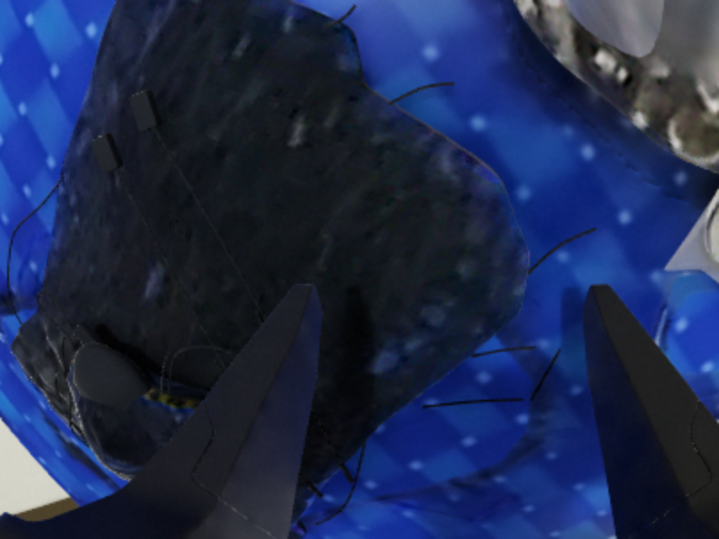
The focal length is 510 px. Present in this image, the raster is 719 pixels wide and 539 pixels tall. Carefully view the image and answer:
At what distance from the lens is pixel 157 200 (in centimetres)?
15.1

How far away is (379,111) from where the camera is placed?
0.441ft

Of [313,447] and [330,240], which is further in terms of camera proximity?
[313,447]

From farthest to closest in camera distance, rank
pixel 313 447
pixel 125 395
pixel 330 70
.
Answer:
pixel 313 447 > pixel 125 395 > pixel 330 70

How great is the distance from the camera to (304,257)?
0.469ft

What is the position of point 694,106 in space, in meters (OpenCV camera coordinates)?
(0.072, -0.034, 0.090)

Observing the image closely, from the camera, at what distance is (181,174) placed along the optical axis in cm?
14.1

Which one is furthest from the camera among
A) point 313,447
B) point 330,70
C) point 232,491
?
point 313,447

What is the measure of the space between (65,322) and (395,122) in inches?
6.06

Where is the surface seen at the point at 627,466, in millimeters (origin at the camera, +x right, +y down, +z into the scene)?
(47, 38, 81)

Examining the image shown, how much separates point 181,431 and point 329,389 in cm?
9.3

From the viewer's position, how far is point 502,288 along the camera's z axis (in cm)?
14.8

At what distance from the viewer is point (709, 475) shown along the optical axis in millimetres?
61

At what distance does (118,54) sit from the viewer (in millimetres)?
141

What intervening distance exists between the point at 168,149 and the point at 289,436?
87 mm

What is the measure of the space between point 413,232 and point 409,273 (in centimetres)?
1.2

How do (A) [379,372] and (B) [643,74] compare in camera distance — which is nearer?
(B) [643,74]

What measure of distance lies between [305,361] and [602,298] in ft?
0.20

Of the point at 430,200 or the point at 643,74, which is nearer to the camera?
the point at 643,74

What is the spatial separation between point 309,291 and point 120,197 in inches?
3.60

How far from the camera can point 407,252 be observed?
142 mm

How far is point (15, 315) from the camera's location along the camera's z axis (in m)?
0.20

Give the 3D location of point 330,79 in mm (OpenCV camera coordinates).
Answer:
(-9, -51, 133)
